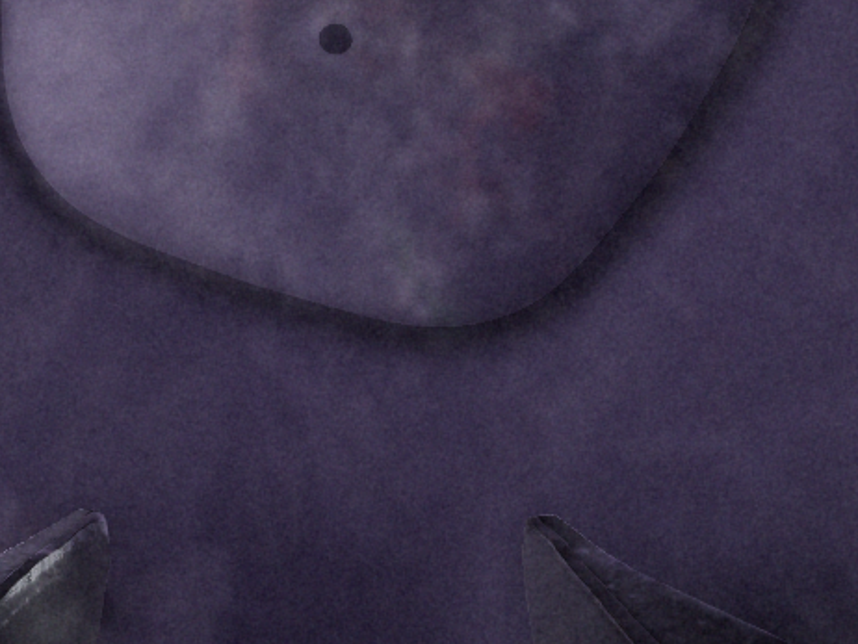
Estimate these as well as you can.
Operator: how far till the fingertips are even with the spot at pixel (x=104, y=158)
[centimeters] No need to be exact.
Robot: Approx. 7 cm.
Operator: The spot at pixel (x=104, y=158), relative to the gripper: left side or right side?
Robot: Pretty sure it's left.
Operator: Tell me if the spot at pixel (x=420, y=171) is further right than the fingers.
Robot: Yes
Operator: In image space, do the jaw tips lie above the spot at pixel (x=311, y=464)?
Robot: No.
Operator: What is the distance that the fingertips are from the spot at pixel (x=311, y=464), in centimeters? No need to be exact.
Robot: It's 7 cm.
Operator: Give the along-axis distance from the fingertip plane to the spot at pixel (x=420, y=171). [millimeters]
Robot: Still 55 mm.
